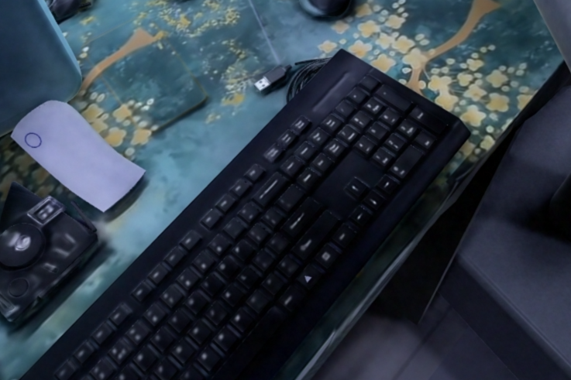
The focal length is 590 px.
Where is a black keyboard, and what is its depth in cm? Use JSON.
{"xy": [338, 183], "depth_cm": 51.0}
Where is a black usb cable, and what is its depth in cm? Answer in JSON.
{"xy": [311, 71], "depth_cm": 58.6}
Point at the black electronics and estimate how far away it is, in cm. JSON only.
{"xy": [22, 240], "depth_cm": 51.3}
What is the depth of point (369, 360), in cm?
123.0
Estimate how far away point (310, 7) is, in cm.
62.3
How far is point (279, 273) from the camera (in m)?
0.479
